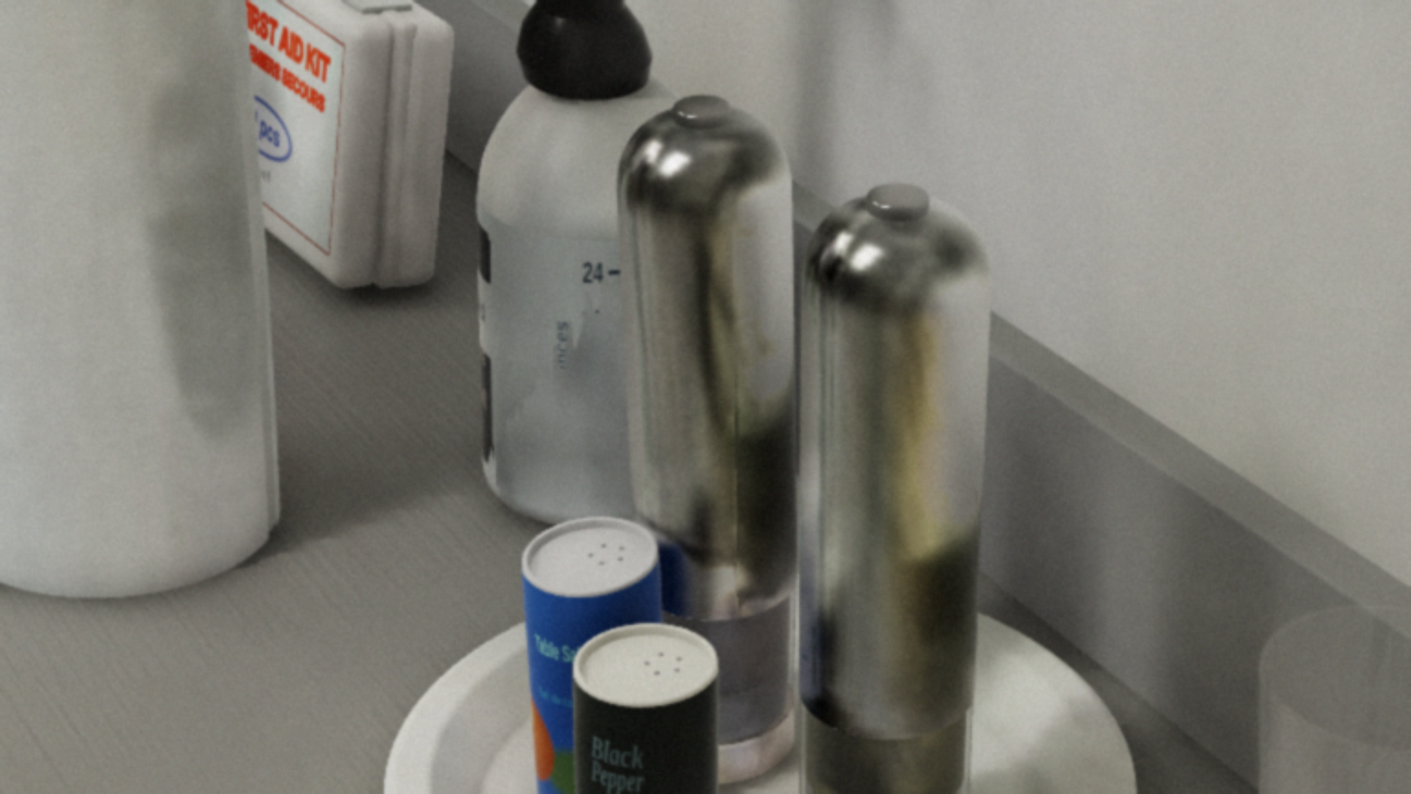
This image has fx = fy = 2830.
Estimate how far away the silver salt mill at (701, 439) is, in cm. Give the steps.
True size ≈ 5.0 cm
Edges: (628, 441), (795, 437)
Size in the image = √((795 − 628)² + (441 − 437)²) = 167 px
Depth = focal length × true size ÷ size in the image = 2830 × 5.0 ÷ 167 = 84.7 cm
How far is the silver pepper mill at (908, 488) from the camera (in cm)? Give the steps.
True size ≈ 5.1 cm
Edges: (799, 487), (982, 489)
Size in the image = √((982 − 799)² + (489 − 487)²) = 183 px
Depth = focal length × true size ÷ size in the image = 2830 × 5.1 ÷ 183 = 78.9 cm
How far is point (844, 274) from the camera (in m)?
0.742
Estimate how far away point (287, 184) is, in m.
1.218
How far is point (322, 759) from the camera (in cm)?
90.8
